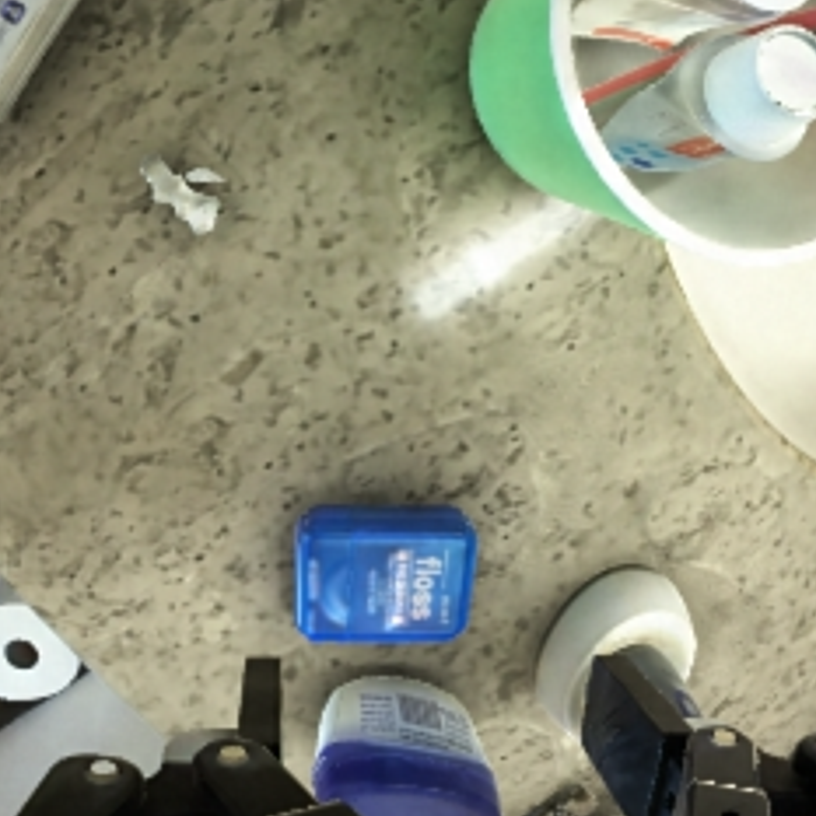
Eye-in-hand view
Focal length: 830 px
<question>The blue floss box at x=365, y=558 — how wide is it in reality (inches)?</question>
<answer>Approx. 2.0 in</answer>
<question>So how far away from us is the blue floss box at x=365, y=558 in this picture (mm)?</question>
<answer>Approx. 233 mm</answer>
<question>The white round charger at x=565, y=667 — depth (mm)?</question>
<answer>Approx. 246 mm</answer>
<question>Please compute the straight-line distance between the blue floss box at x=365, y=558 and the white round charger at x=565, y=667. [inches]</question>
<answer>Approx. 2.9 in</answer>
